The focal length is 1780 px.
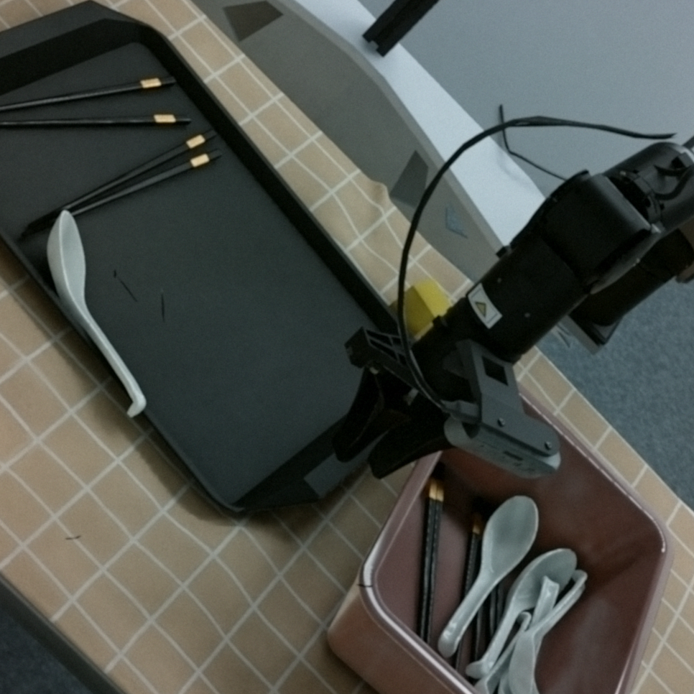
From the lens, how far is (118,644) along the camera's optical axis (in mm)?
1153

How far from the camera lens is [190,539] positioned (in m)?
1.238

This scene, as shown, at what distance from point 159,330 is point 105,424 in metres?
0.103

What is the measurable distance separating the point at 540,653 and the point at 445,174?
1.605 ft

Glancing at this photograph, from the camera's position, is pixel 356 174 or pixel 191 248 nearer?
pixel 191 248

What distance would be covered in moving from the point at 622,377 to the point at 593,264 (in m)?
1.938

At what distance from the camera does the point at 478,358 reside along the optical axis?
1138 millimetres

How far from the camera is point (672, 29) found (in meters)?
2.086

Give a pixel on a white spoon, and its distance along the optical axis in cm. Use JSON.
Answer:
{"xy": [503, 537], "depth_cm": 141.6}

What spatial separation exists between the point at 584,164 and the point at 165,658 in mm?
829

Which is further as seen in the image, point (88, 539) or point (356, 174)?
point (356, 174)

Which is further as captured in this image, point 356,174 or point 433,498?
point 356,174

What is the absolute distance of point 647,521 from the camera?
1.423 meters

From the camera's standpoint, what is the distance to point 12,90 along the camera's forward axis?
4.485 ft

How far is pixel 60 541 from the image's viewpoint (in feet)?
3.846

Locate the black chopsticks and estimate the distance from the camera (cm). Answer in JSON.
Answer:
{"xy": [427, 628], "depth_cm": 132.4}

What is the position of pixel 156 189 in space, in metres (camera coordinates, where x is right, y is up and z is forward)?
(-0.150, 0.124, 1.407)

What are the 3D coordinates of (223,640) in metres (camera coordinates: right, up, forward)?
(-0.084, -0.201, 1.212)

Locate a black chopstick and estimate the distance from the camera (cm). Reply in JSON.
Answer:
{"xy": [423, 589], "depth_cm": 134.3}

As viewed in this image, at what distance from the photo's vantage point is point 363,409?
1.213 meters
